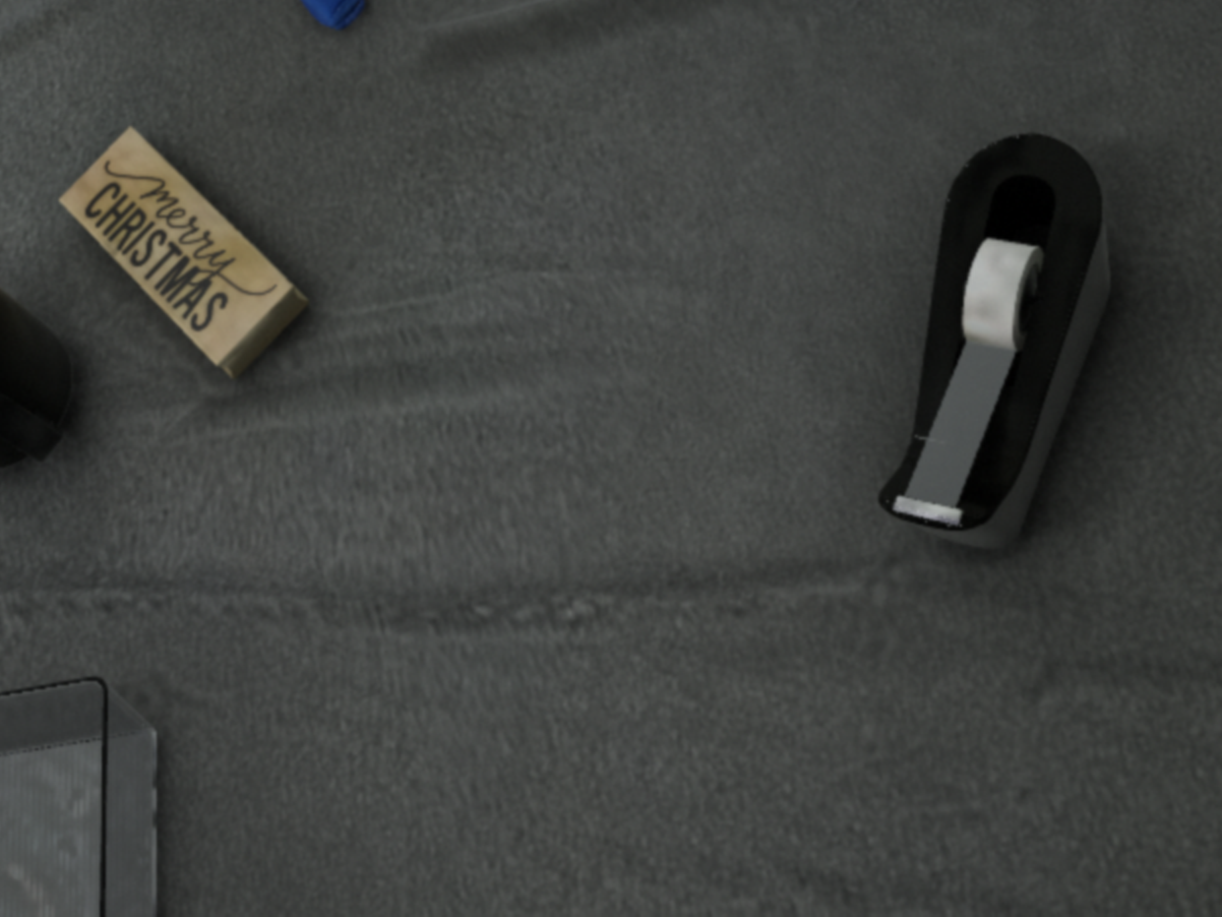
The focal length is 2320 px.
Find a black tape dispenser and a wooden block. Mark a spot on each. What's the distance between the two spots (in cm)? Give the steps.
Black tape dispenser: pixel (940, 482), depth ≈ 85.9 cm
Wooden block: pixel (194, 277), depth ≈ 107.3 cm
Offset in the image plane ≈ 31.0 cm
Depth offset = 107.3 - 85.9 = 21.4 cm
Straight-line distance = sqrt(offset in the image plane^2 + depth offset^2) = sqrt(31.0^2 + 21.4^2) = 37.7 cm
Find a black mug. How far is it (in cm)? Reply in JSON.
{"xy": [23, 383], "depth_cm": 105.9}
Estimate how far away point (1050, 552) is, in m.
0.902
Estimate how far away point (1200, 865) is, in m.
0.839
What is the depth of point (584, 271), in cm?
102.4
